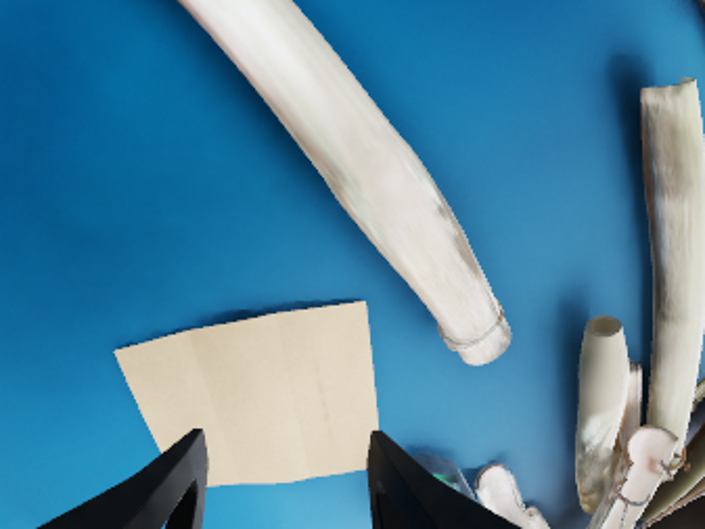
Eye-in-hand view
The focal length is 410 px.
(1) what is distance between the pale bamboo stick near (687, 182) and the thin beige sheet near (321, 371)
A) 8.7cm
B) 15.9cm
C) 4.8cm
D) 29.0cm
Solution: B)
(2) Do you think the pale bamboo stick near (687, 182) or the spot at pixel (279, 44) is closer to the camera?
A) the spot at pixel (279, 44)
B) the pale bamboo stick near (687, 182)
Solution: A)
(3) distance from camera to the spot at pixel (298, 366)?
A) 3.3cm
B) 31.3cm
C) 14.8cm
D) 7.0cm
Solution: C)
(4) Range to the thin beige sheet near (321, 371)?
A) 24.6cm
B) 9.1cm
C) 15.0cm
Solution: C)
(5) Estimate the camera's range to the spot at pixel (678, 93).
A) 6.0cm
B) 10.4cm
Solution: B)
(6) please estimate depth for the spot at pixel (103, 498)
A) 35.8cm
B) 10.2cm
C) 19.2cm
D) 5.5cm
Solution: D)
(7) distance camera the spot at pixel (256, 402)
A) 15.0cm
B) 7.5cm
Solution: A)
